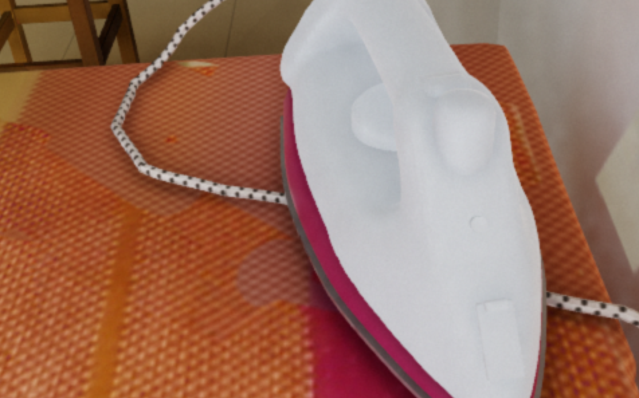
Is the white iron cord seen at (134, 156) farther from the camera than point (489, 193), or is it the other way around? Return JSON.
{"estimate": "white iron cord seen at (134, 156)"}
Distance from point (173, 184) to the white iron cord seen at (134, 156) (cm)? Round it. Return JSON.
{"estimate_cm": 3}
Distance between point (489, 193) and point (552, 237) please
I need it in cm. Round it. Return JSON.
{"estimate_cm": 11}
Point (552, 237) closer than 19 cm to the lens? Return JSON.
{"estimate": false}
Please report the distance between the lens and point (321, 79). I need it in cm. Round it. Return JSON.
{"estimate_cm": 42}
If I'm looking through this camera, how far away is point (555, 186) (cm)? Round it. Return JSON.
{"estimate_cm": 42}
